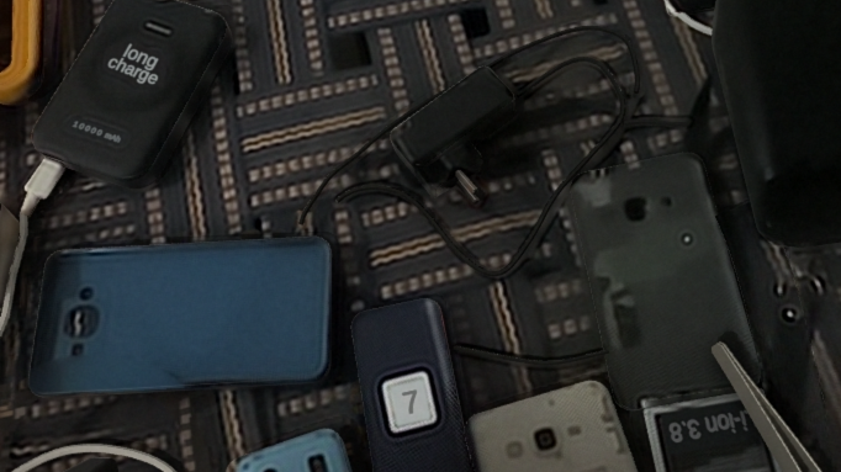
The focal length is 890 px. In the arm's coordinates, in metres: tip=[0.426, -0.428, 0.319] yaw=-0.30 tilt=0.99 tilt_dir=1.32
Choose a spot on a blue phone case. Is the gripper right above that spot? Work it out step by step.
Blue phone case: at (138, 322)
Going straight down, the gripper lands: below the image
Gap right in the image: about -0.193 m
Gap up in the image: about 0.152 m
Image right, in the arm's axes = (cos(yaw), sin(yaw)) = (cos(-0.30), sin(-0.30)) = (0.955, -0.296)
Image up, in the arm's axes = (-sin(yaw), cos(yaw)) = (0.296, 0.955)
Move = gap right * image right + gap up * image up = -0.193 * (0.955, -0.296) + 0.152 * (0.296, 0.955) = (-0.139, 0.202) m
New position = tip + move = (0.426, -0.428) + (-0.139, 0.202) = (0.287, -0.226) m
Length of the move = sqrt((-0.139)^2 + 0.202^2) = 0.245 m
Lined up (within 0.02 m)? 0.245 >= 0.02, so no
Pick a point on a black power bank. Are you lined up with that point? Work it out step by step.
Black power bank: at (143, 97)
Going straight down, the gripper lands: below the image
Gap right in the image: about -0.213 m
Gap up in the image: about 0.272 m
Image right, in the arm's axes = (cos(yaw), sin(yaw)) = (cos(-0.30), sin(-0.30)) = (0.955, -0.296)
Image up, in the arm's axes = (-sin(yaw), cos(yaw)) = (0.296, 0.955)
Move = gap right * image right + gap up * image up = -0.213 * (0.955, -0.296) + 0.272 * (0.296, 0.955) = (-0.123, 0.323) m
New position = tip + move = (0.426, -0.428) + (-0.123, 0.323) = (0.303, -0.105) m
Length of the move = sqrt((-0.123)^2 + 0.323^2) = 0.346 m
Lined up (within 0.02 m)? 0.346 >= 0.02, so no
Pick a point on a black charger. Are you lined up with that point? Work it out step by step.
Black charger: at (440, 131)
Going straight down, the gripper lands: below the image
Gap right in the image: about -0.049 m
Gap up in the image: about 0.251 m
Image right, in the arm's axes = (cos(yaw), sin(yaw)) = (cos(-0.30), sin(-0.30)) = (0.955, -0.296)
Image up, in the arm's axes = (-sin(yaw), cos(yaw)) = (0.296, 0.955)
Move = gap right * image right + gap up * image up = -0.049 * (0.955, -0.296) + 0.251 * (0.296, 0.955) = (0.028, 0.254) m
New position = tip + move = (0.426, -0.428) + (0.028, 0.254) = (0.454, -0.174) m
Length of the move = sqrt(0.028^2 + 0.254^2) = 0.256 m
Lined up (within 0.02 m)? 0.256 >= 0.02, so no
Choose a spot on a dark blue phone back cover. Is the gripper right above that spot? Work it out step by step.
Dark blue phone back cover: at (407, 355)
Going straight down, the gripper lands: below the image
Gap right in the image: about -0.060 m
Gap up in the image: about 0.141 m
Image right, in the arm's axes = (cos(yaw), sin(yaw)) = (cos(-0.30), sin(-0.30)) = (0.955, -0.296)
Image up, in the arm's axes = (-sin(yaw), cos(yaw)) = (0.296, 0.955)
Move = gap right * image right + gap up * image up = -0.060 * (0.955, -0.296) + 0.141 * (0.296, 0.955) = (-0.016, 0.152) m
New position = tip + move = (0.426, -0.428) + (-0.016, 0.152) = (0.410, -0.276) m
Length of the move = sqrt((-0.016)^2 + 0.152^2) = 0.153 m
Lined up (within 0.02 m)? 0.153 >= 0.02, so no
